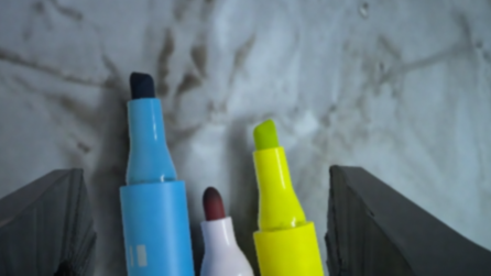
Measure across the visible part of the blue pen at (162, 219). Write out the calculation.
Physical size ≈ 1.5 cm
Opposite edges: (123, 224), (188, 217)
Apparent size = √((188 − 123)² + (224 − 217)²) = 65 px
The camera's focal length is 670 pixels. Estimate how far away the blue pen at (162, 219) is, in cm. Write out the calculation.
Distance from the camera = focal length × physical size ÷ apparent size = 670 × 1.5 ÷ 65 = 15.5 cm
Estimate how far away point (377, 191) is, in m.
0.080
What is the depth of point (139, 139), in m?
0.152
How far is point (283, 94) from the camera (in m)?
0.176
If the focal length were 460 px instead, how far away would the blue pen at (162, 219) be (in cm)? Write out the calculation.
Distance from the camera = focal length × physical size ÷ apparent size = 460 × 1.5 ÷ 65 = 10.6 cm
